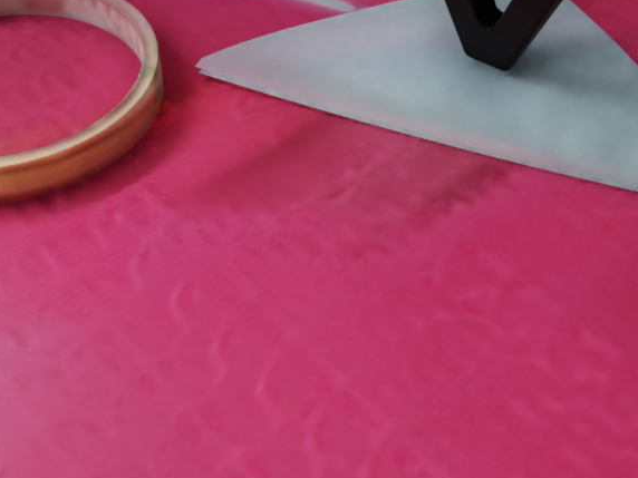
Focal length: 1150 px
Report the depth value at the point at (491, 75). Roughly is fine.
roughly 13 inches

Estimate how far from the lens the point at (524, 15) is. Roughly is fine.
roughly 12 inches

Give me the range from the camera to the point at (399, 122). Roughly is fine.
roughly 12 inches

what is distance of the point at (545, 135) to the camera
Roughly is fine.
roughly 12 inches

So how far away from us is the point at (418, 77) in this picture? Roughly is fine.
roughly 13 inches

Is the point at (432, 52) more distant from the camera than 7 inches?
yep

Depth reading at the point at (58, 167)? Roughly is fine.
roughly 11 inches

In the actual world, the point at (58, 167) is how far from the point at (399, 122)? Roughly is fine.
roughly 4 inches

